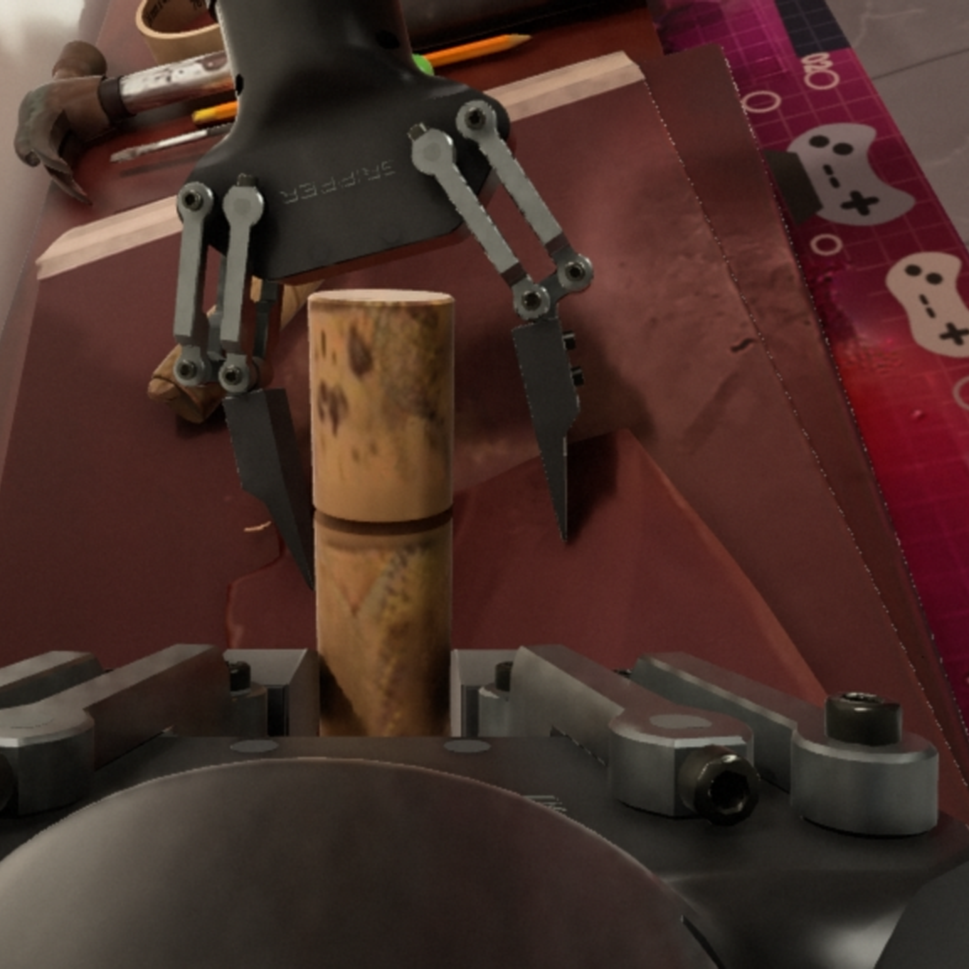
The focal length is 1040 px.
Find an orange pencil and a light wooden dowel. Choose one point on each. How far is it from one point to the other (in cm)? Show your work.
Orange pencil: pixel (466, 54), depth ~ 46.5 cm
Light wooden dowel: pixel (402, 660), depth ~ 17.0 cm
Gap in the image plane ~ 22.2 cm
Depth gap = 46.5 - 17.0 = 29.5 cm
Total distance = sqrt(gap in the image plane**2 + depth gap**2) = sqrt(22.2**2 + 29.5**2) = 36.9 cm
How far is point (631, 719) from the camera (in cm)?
8.3
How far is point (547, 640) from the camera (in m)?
0.273
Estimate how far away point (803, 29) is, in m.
0.434
